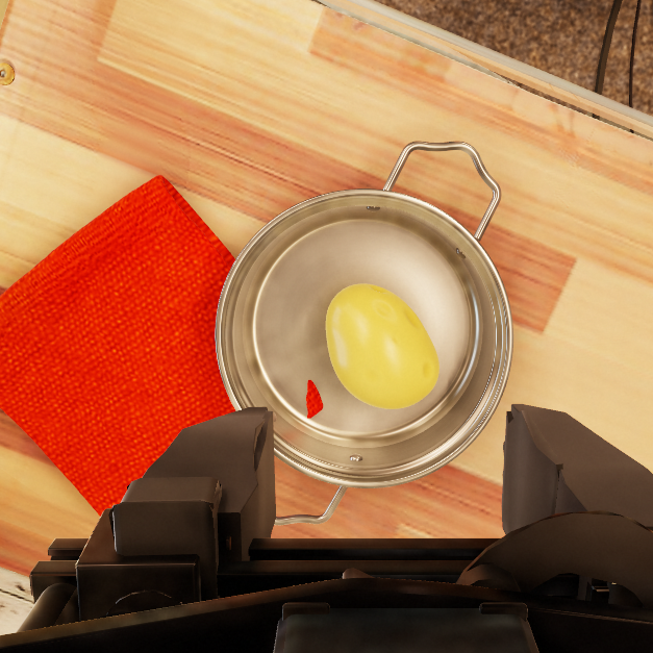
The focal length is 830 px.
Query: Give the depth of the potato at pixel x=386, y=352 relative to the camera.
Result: 26.5 centimetres
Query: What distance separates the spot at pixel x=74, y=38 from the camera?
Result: 29.1 centimetres
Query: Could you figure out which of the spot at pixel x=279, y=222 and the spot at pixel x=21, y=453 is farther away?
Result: The spot at pixel x=21, y=453
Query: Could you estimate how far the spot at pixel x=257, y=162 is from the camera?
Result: 29.5 centimetres
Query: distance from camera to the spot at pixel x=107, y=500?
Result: 31.4 centimetres
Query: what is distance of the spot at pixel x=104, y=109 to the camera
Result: 29.5 centimetres
